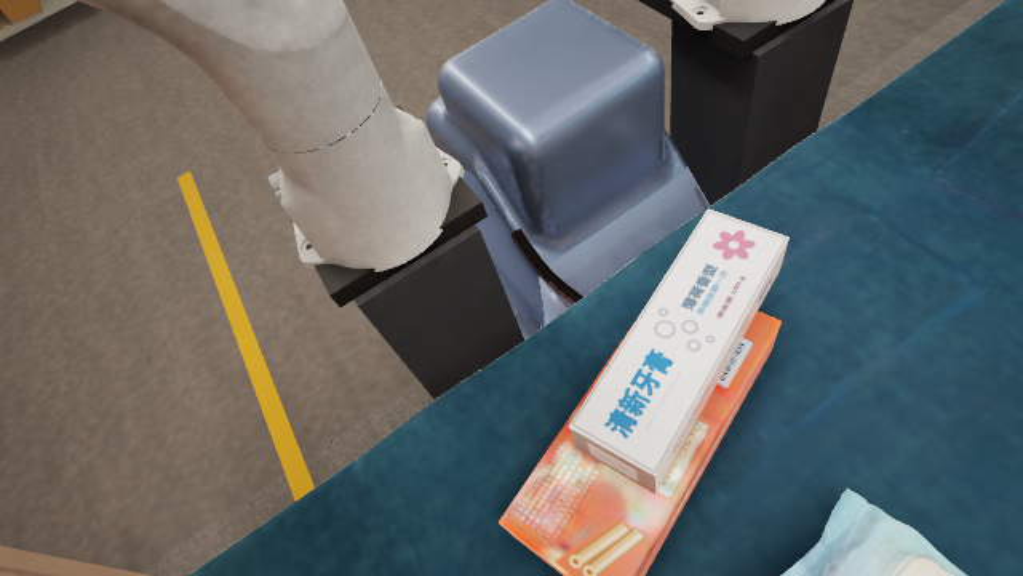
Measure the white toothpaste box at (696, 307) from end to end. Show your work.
Actual size ≈ 19.7 cm
Opposite edges: (608, 466), (744, 221)
Size in pixels = √((744 - 608)² + (466 - 221)²) = 280 px
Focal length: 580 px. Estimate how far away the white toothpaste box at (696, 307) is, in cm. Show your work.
Depth = focal length · actual size / size in pixels = 580 · 19.7 / 280 = 40.8 cm
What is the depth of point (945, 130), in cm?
52.1
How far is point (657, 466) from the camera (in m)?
0.334
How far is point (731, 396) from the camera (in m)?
0.387
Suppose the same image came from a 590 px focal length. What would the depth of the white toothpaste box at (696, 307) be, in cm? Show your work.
Depth = focal length · actual size / size in pixels = 590 · 19.7 / 280 = 41.5 cm
